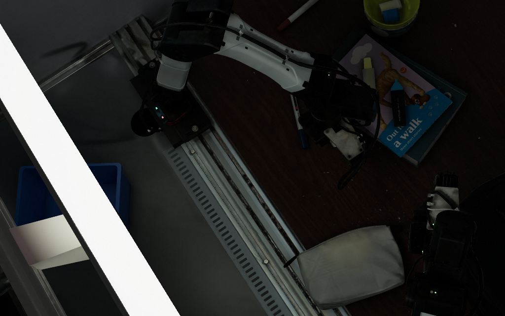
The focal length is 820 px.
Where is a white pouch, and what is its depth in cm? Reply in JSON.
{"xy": [348, 273], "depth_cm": 154.8}
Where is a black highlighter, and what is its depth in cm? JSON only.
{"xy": [395, 95], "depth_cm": 163.1}
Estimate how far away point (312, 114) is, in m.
1.54
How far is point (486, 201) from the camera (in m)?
1.52
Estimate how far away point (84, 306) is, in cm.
164.5
